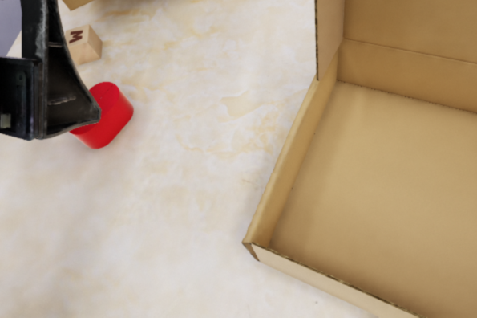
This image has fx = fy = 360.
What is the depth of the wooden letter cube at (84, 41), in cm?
40.9
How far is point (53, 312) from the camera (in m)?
0.30
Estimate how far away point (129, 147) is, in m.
0.36
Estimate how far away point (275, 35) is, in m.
0.40
